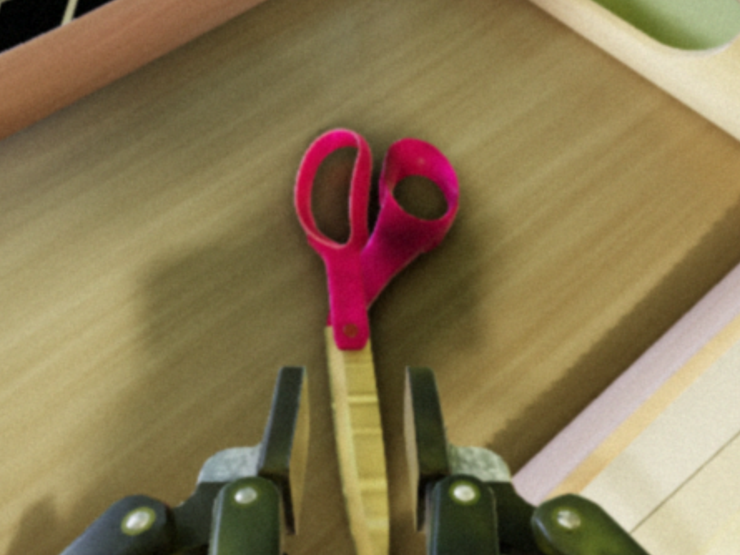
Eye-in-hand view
So which is further, the spot at pixel (5, 417) or the spot at pixel (684, 40)?
Answer: the spot at pixel (684, 40)
Tell me the distance from the camera to the red handled scissors at (366, 492). No need to be exact.
Answer: 9 inches
Let me know the depth of the spot at pixel (670, 466). No need to be exact.
Answer: 9 inches
Ranking the spot at pixel (388, 289) and the spot at pixel (401, 444) by distance from the camera, which comes out farther?
Answer: the spot at pixel (388, 289)
Determine whether the spot at pixel (504, 201) or the spot at pixel (301, 477) is closer to the camera.
Answer: the spot at pixel (301, 477)
